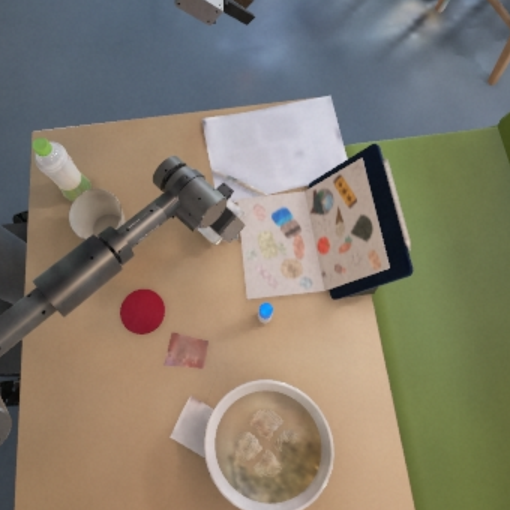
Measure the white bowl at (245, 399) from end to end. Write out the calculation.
True size ~ 21.0 cm
Edge pixels: (220, 400), (317, 497)
Size in the image = sqrt((317 - 220)**2 + (497 - 400)**2) = 137 px
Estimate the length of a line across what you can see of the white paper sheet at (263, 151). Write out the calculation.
True size ~ 29.4 cm
Edge pixels: (210, 162), (340, 136)
Size in the image = sqrt((340 - 210)**2 + (162 - 136)**2) = 133 px
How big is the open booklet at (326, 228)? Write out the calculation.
True size ~ 27.2 cm
Edge pixels: (241, 249), (377, 216)
Size in the image = sqrt((377 - 241)**2 + (249 - 216)**2) = 140 px
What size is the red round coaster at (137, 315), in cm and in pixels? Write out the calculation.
True size ~ 9.1 cm
Edge pixels: (142, 289), (142, 334)
Size in the image = 334 - 289 = 45 px
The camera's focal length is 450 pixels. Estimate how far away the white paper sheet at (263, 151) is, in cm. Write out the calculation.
Distance from the camera = focal length * true size / size in the image = 450 * 29.4 / 133 = 99.5 cm
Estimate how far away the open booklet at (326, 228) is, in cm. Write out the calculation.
Distance from the camera = focal length * true size / size in the image = 450 * 27.2 / 140 = 87.4 cm
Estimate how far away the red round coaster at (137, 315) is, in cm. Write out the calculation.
Distance from the camera = focal length * true size / size in the image = 450 * 9.1 / 45 = 91.0 cm
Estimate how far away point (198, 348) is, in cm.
88.6
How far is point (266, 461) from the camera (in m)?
0.74
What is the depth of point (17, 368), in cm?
135.3
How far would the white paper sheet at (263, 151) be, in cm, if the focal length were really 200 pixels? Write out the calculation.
Distance from the camera = focal length * true size / size in the image = 200 * 29.4 / 133 = 44.2 cm
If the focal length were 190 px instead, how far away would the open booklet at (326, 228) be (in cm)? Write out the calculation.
Distance from the camera = focal length * true size / size in the image = 190 * 27.2 / 140 = 36.9 cm
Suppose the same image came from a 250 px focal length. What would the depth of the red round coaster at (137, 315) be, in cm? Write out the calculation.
Distance from the camera = focal length * true size / size in the image = 250 * 9.1 / 45 = 50.6 cm
